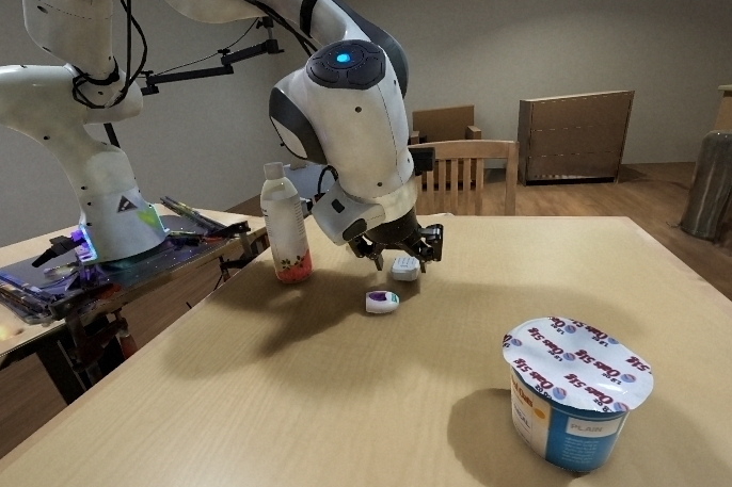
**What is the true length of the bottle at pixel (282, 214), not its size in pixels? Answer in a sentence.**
I'd guess 18.5 centimeters.

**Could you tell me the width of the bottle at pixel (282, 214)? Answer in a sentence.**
It's about 6.3 centimeters across.

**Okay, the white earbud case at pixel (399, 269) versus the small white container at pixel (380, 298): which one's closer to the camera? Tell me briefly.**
the small white container

